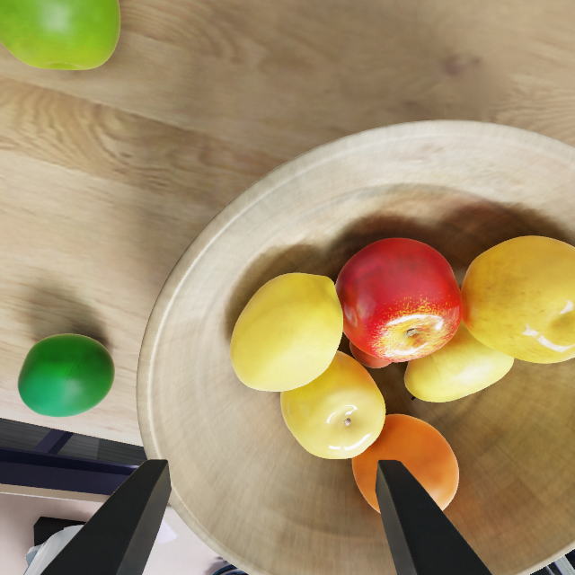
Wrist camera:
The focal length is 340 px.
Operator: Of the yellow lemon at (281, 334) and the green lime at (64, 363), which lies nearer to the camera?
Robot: Should be the yellow lemon.
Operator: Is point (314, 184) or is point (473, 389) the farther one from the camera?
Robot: It would be point (473, 389).
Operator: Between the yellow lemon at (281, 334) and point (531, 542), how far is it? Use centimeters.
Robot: It comes to 23.4cm.
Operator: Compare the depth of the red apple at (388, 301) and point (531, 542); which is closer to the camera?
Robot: the red apple at (388, 301)
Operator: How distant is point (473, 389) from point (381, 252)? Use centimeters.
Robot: Just about 12.1cm.
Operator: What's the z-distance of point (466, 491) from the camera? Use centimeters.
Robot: Roughly 26.9cm.
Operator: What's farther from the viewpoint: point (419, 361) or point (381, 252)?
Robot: Farther: point (419, 361)
